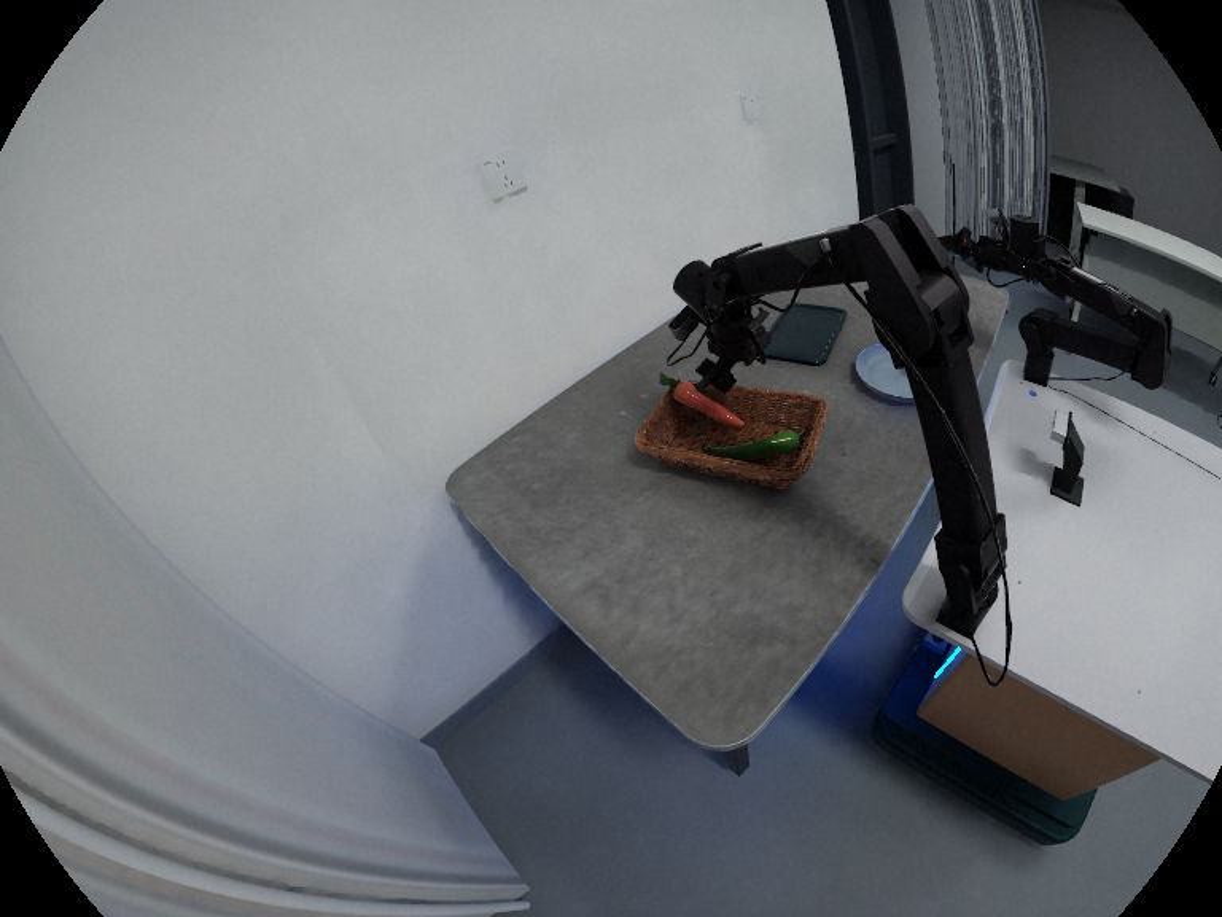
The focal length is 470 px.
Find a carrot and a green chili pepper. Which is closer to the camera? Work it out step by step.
Carrot: at (691, 397), depth ≈ 80.9 cm
Green chili pepper: at (788, 441), depth ≈ 69.9 cm
Comparison: 69.9 < 80.9
Closer to the camera: green chili pepper
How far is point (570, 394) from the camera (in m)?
1.052
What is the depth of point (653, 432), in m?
0.798
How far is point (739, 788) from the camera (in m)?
0.951
